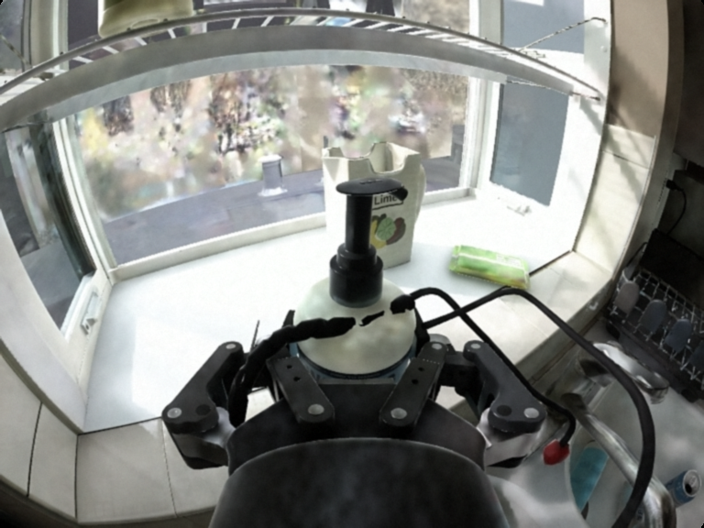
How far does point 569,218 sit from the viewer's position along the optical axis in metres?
0.50

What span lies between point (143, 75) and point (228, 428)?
41.5 cm

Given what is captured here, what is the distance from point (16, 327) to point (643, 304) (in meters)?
1.02

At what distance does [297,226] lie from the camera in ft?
1.85

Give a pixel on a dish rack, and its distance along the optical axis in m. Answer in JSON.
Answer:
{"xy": [629, 293], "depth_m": 0.348}

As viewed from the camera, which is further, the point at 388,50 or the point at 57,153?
the point at 57,153

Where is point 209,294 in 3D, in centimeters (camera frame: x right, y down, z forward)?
(-21.3, 4.6, 41.5)

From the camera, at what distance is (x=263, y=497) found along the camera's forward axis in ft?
0.14

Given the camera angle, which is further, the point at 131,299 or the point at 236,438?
the point at 131,299

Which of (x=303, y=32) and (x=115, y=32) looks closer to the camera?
(x=115, y=32)

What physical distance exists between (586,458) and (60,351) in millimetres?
824

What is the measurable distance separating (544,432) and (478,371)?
295 millimetres

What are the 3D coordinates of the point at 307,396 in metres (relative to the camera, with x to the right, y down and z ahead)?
(-0.015, 0.044, 0.093)

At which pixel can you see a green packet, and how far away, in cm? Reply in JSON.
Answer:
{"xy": [495, 265], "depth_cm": 44.1}

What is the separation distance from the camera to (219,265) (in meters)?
0.48

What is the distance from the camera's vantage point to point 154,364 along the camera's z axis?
0.983 feet

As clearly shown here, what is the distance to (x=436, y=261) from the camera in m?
0.48

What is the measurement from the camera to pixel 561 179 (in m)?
0.51

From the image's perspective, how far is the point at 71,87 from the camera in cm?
13.6
